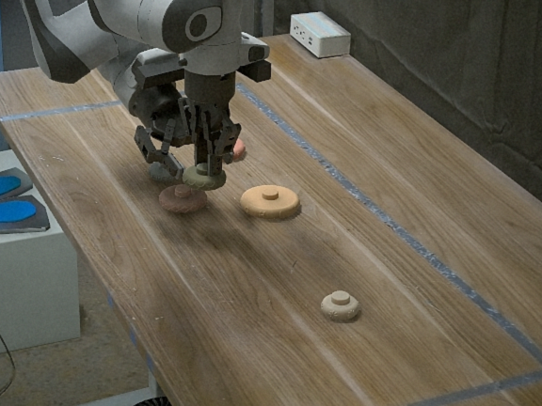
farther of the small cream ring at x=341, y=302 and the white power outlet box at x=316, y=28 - the white power outlet box
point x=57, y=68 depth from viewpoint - 2.10 m
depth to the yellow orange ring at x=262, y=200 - 2.20 m
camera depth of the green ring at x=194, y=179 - 2.08 m
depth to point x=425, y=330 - 1.91 m
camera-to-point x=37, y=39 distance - 2.10 m
